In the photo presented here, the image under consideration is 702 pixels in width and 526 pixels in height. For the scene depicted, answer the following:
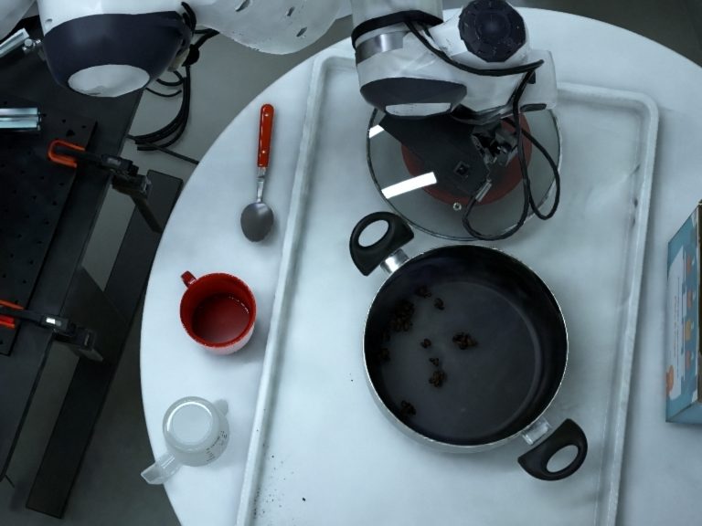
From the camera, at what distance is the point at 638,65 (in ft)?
6.446

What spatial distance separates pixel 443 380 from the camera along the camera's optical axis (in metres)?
1.854

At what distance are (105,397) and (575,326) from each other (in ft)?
3.200

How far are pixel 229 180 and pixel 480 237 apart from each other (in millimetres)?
410

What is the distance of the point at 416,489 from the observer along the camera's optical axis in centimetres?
182.3

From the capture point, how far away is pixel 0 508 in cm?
255.7

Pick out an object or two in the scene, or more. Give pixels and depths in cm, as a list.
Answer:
- black pot (511, 312): 187.5 cm
- red cup (226, 310): 187.5 cm
- red-handled spoon (251, 215): 190.1 cm
- clear measuring cup (198, 422): 176.1 cm

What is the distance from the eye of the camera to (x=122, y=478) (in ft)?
8.439

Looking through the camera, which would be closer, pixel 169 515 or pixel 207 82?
pixel 169 515

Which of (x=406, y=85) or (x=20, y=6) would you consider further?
(x=406, y=85)

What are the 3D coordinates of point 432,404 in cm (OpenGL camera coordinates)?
(10.1, -17.4, -184.6)

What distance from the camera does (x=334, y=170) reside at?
1919mm

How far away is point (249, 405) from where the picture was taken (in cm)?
184.9

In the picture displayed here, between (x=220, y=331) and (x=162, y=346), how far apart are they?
0.075 meters

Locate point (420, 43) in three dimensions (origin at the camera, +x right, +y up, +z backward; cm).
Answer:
(7.1, 22.2, -151.7)

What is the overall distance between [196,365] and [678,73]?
0.732 meters

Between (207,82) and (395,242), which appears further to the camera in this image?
(207,82)

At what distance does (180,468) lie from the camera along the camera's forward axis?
1.829 meters
